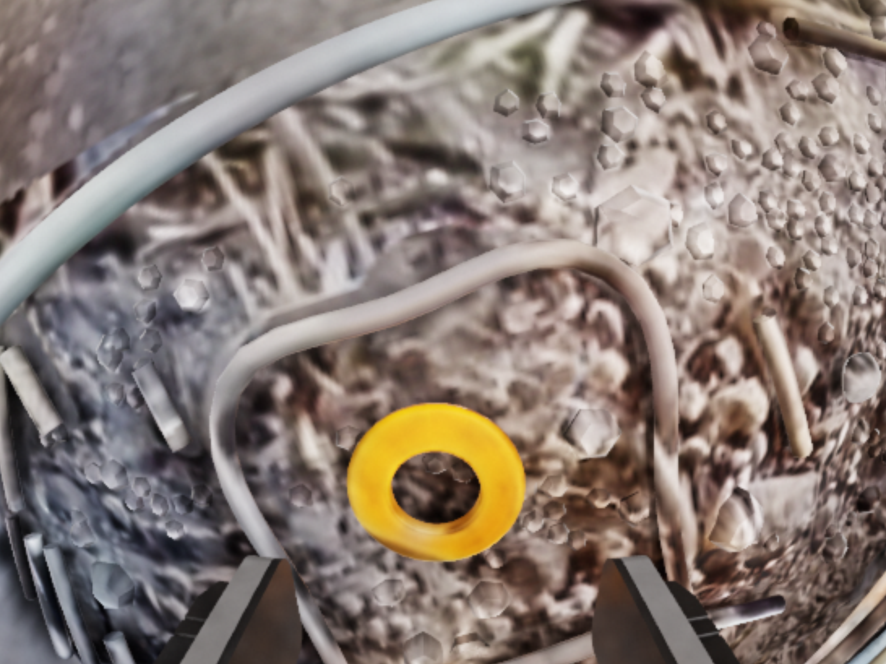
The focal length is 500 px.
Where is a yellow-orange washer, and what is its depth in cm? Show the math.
Location: (412, 429)
Endpoints: (347, 482), (525, 482)
Apparent size = 525 - 347 = 178 px
Real size ≈ 4.0 cm
Distance = focal length × real size / apparent size = 500 × 4.0 / 178 = 11.2 cm
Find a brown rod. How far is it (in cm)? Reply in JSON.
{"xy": [797, 33], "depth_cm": 8.2}
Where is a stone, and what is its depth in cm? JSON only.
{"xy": [862, 385], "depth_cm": 10.6}
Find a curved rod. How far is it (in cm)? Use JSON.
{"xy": [109, 185], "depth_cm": 4.9}
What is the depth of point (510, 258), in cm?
9.6
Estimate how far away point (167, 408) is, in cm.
10.7
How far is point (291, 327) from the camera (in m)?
0.097
